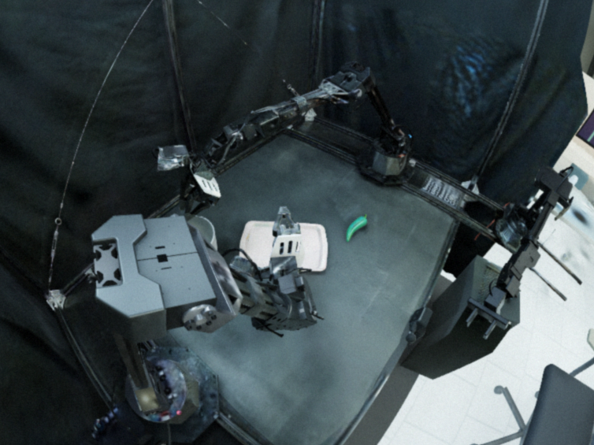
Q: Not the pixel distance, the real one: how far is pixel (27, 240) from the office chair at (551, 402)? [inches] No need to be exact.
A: 72 inches.
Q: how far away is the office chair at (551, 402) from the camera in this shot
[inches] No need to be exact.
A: 24 inches.
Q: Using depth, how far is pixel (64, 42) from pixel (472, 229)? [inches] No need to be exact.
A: 58 inches.
